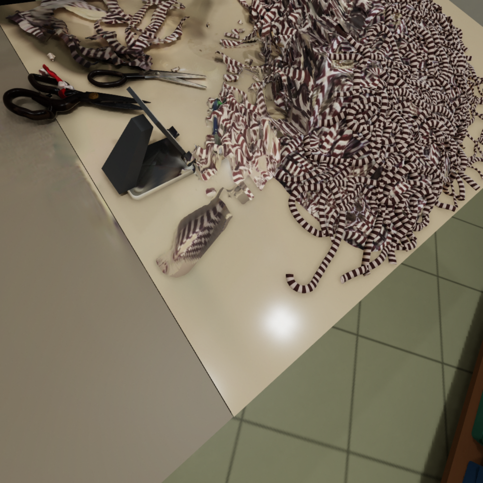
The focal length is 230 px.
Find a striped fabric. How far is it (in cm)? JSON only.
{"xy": [192, 230], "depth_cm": 35.3}
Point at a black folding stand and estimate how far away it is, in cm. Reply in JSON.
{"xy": [146, 170], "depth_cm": 36.9}
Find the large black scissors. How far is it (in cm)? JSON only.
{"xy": [70, 97], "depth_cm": 38.1}
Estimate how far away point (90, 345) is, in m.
0.284
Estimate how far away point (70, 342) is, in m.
0.281
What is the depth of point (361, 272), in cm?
37.1
